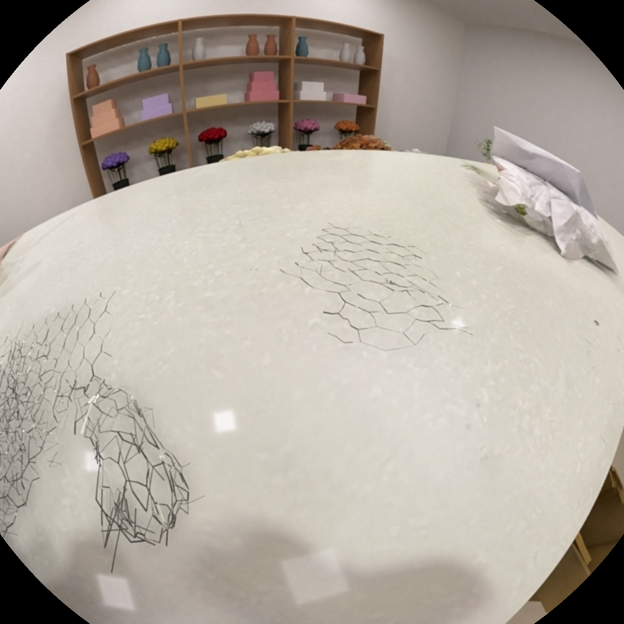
The z-distance from the camera to pixel <300, 566> is 7 cm.
Pixel <196, 458> has a depth from the camera of 11 cm.
Weighing pixel <21, 385> against the dark wireframe mesh capsule at <173, 518> for camera distance, the nearer is the dark wireframe mesh capsule at <173, 518>.
The Euclidean distance from the dark wireframe mesh capsule at <173, 518> to pixel <590, 367> measures 32 cm.
As the crow flies, pixel <196, 458> to pixel <34, 238> is 54 cm.
From pixel <285, 523> to pixel <300, 566> it is 2 cm.
Measured from the camera, pixel <290, 457> is 11 cm away.
Checking pixel <285, 523> against pixel <34, 238>, the farther from the camera turns out to be pixel <34, 238>.
